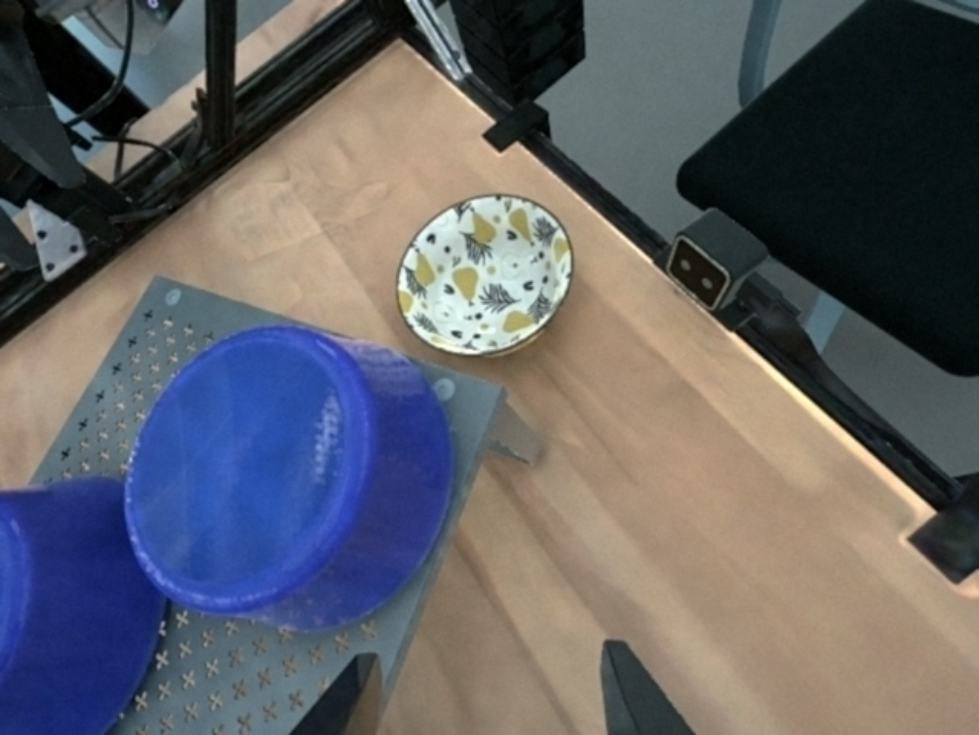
(1) How far must the jaws travel forward to reach the level of the grey perforated shelf riser at <490, 411>?
Solution: I'd say 10.3 centimeters.
(2) How deep is the blue bowl at <243, 524> relative to the fingertips, in the gripper's pointing direction?
Solution: That'd be 5.2 centimeters.
(3) How far should you strafe to line up with the spot at pixel <288, 253>?
Solution: Should be 18.5 centimeters to the left.
(4) Question for the scene: gripper goes 20 centimeters ahead in its facing direction — is the spot at pixel <288, 253> still beyond it? True or false?
Solution: True
(5) What's the distance from the claw tips to the spot at pixel <196, 460>?
Solution: Something like 12.0 centimeters.
(6) Looking at this frame, should the TCP go left to align with the blue bowl at <243, 524>? True or false?
Solution: True
(7) Estimate the distance between the fingertips and the spot at pixel <531, 498>.
Solution: I'd put it at 21.5 centimeters.
